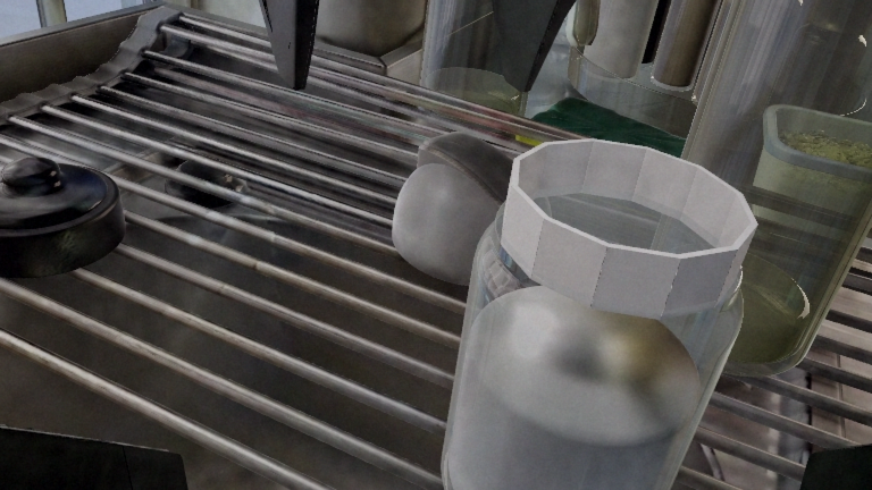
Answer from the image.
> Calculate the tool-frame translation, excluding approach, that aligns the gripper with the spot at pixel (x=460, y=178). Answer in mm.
Right 2 millimetres; down 24 millimetres.
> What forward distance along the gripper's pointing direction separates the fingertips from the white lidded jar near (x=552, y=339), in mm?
50 millimetres.
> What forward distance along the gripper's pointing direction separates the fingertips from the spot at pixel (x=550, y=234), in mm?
55 millimetres.
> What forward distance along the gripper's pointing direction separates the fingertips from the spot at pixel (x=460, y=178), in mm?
199 millimetres.
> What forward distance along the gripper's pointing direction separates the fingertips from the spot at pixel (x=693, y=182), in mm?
89 millimetres.
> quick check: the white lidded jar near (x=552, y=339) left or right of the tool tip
Right.
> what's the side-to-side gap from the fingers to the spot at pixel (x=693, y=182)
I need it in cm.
Right 5.6 centimetres.
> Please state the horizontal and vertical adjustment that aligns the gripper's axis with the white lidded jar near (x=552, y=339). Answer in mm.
Right 16 millimetres; down 13 millimetres.
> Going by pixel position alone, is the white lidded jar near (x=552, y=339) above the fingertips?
Yes.
